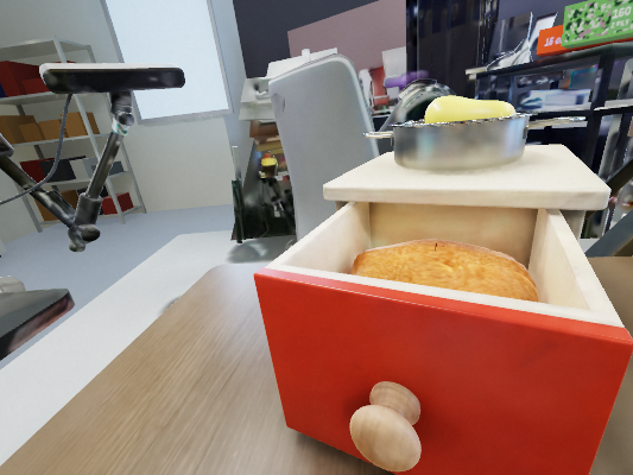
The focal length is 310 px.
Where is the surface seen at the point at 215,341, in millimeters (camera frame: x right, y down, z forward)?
(-77, 80, 239)

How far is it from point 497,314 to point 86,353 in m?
1.767

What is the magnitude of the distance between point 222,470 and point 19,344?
0.260 meters

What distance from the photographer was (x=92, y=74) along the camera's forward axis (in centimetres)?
41.6

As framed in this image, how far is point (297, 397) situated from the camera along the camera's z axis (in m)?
0.141

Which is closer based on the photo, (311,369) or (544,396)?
(544,396)

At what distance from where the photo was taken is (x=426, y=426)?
0.110 m

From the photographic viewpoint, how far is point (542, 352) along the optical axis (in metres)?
0.080

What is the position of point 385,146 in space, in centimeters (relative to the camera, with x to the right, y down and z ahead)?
(20.4, -26.5, 88.7)

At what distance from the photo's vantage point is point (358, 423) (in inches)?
3.84

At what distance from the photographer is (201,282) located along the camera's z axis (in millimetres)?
336

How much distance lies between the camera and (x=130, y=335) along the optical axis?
1.481m

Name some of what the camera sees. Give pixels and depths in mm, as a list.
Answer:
- silver pot (505, 139): 185 mm

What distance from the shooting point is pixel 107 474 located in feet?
0.504

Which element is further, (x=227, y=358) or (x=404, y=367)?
(x=227, y=358)

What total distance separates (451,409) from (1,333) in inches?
14.35

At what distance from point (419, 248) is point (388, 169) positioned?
0.083 m

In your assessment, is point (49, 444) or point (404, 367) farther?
point (49, 444)
